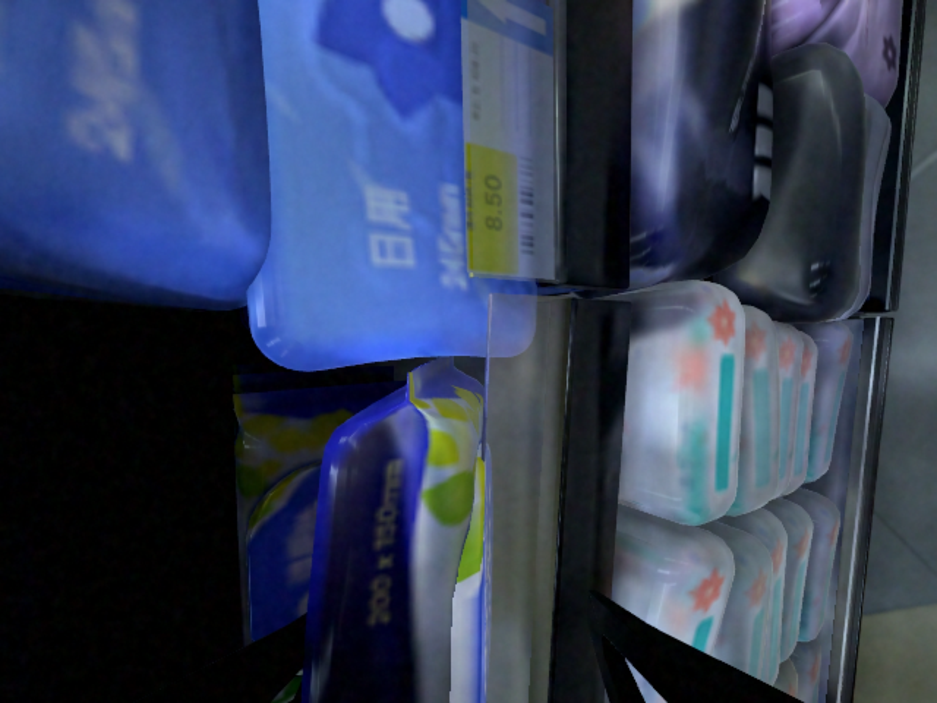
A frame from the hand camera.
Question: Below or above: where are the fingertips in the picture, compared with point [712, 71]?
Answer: The fingertips appear below point [712, 71] in the picture.

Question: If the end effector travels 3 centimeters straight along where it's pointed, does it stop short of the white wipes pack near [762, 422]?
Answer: Yes

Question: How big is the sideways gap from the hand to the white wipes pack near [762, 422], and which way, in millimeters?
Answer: My estimate is 159 millimeters to the right.

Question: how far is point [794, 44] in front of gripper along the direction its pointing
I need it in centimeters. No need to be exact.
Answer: I'd say 8 centimeters.

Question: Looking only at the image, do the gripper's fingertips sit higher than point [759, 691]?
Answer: Yes.

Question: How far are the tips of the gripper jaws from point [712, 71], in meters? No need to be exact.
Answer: approx 0.25 meters

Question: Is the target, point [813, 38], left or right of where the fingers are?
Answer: Right, judging by the image.

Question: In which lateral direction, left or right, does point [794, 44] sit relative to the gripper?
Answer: Looks like right.

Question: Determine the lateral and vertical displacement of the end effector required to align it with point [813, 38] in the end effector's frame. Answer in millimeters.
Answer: Shift 192 millimeters to the right and 266 millimeters up.

